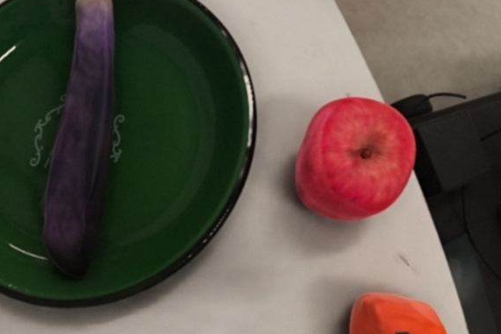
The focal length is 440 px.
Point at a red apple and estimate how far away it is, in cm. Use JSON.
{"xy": [354, 135], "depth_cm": 23.0}
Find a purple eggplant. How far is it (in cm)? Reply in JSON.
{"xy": [70, 233], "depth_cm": 23.8}
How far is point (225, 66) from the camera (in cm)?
26.8
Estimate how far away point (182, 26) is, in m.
0.275
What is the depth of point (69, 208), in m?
0.242
